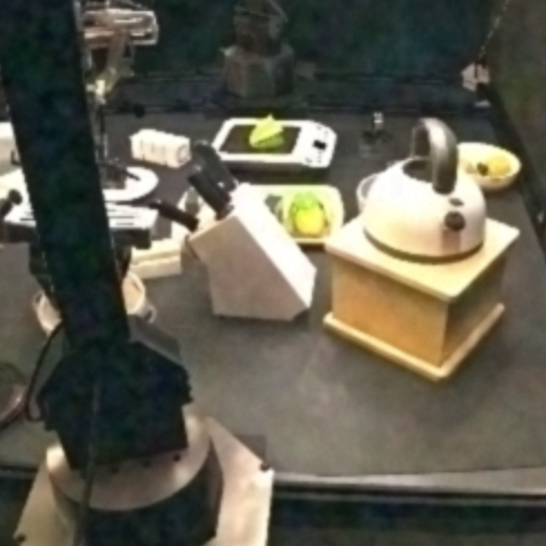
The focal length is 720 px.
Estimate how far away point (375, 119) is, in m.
1.047
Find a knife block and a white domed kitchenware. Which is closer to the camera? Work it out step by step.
Knife block: at (248, 277), depth ≈ 75.4 cm
White domed kitchenware: at (406, 221), depth ≈ 65.6 cm
Compare the depths: 65.6 < 75.4
Answer: white domed kitchenware
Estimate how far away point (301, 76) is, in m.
1.307
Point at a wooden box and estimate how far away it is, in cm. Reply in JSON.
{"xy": [420, 328], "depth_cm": 69.8}
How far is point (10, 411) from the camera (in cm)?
68.3
